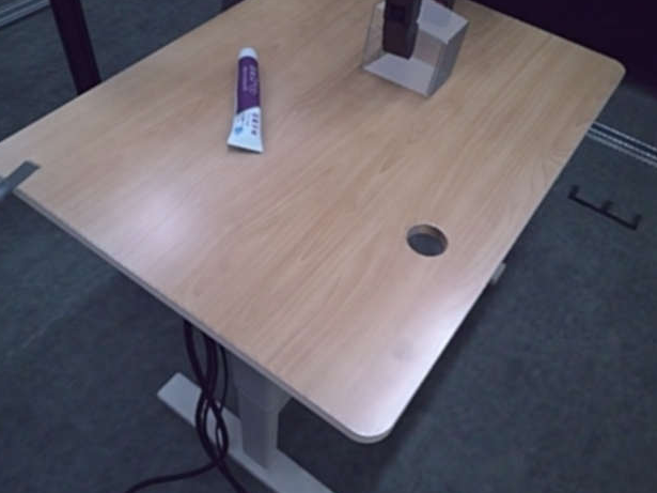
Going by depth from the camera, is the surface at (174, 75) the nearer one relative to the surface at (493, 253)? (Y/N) N
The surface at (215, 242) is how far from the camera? The surface at (215, 242) lies at roughly 654 millimeters from the camera.
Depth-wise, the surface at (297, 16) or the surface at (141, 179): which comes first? For the surface at (297, 16) versus the surface at (141, 179), closer to the camera is the surface at (141, 179).
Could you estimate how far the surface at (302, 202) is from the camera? In camera coordinates, the surface at (302, 202) has a depth of 702 millimeters.
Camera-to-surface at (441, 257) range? The surface at (441, 257) lies at roughly 668 millimeters from the camera.
